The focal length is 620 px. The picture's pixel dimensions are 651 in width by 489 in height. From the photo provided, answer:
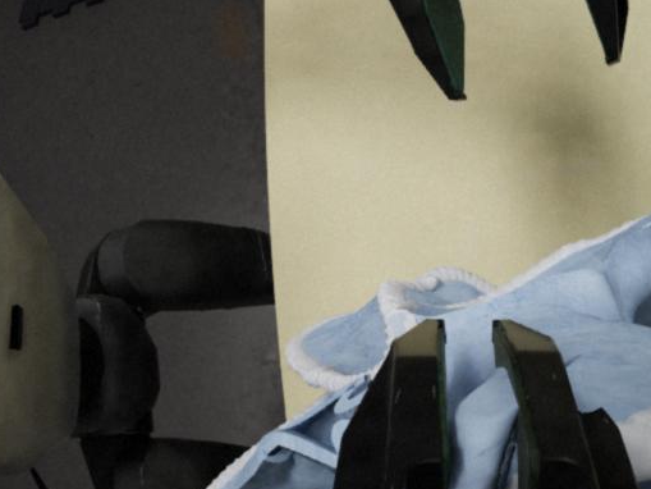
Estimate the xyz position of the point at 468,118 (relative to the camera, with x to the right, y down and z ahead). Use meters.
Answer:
(0.108, -0.098, 0.457)

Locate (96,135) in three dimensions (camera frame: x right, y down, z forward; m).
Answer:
(-0.602, -0.281, 1.521)

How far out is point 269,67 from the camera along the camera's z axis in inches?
20.19

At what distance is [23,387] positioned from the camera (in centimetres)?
34.5

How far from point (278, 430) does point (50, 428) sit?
0.28 metres

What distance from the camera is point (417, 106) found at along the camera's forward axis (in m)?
0.47

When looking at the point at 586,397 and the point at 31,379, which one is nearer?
the point at 586,397

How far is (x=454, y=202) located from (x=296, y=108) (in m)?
0.15

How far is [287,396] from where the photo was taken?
42.9 cm

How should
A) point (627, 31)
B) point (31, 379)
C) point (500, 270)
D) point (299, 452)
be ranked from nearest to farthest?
point (299, 452) → point (31, 379) → point (500, 270) → point (627, 31)

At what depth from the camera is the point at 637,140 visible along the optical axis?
42.1cm

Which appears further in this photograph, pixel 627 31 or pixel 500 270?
pixel 627 31

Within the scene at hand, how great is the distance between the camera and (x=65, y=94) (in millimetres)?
1594

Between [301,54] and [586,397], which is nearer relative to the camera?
[586,397]

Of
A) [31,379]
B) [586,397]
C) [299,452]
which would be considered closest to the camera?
[586,397]

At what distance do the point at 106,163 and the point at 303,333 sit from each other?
4.312 feet

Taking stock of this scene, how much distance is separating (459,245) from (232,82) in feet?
3.78

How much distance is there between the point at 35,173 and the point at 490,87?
55.80 inches

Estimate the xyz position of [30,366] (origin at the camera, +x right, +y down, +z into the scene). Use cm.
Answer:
(-18.9, 7.4, 35.6)

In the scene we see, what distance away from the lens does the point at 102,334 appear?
1.771ft

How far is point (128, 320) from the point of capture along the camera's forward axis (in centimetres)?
57.2

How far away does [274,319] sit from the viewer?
1.27 metres

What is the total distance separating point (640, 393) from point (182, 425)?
1265 mm
